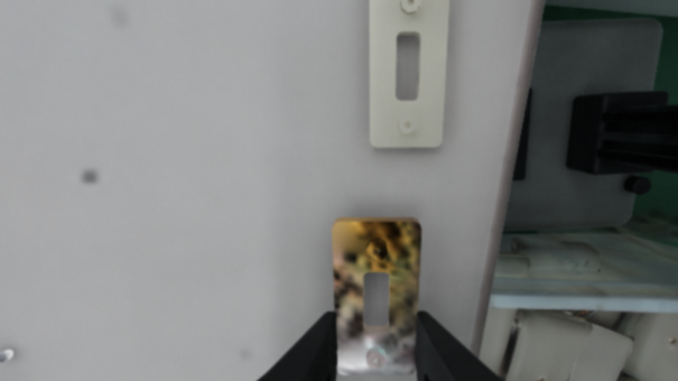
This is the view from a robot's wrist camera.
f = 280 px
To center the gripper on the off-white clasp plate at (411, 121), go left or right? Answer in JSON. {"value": "right"}
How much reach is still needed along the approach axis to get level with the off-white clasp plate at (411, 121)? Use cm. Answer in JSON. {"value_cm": 1.9}
